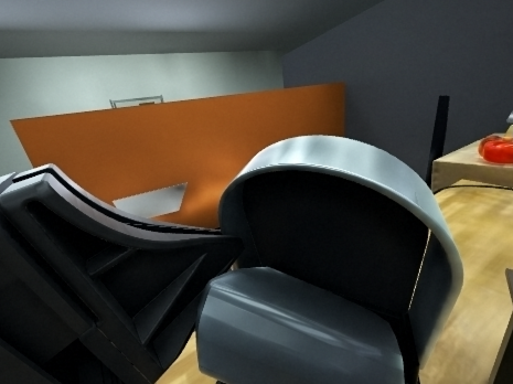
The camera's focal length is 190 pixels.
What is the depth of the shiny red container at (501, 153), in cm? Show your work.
Actual span ≈ 11.9 cm
Edges: (502, 163), (504, 137)
Span in pixels = sqrt((504 - 502)^2 + (163 - 137)^2) = 26 px
Depth = focal length * actual span / span in pixels = 190 * 11.9 / 26 = 87.0 cm
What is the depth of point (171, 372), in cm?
36.7
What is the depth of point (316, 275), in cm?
15.0
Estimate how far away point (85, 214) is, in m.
0.06
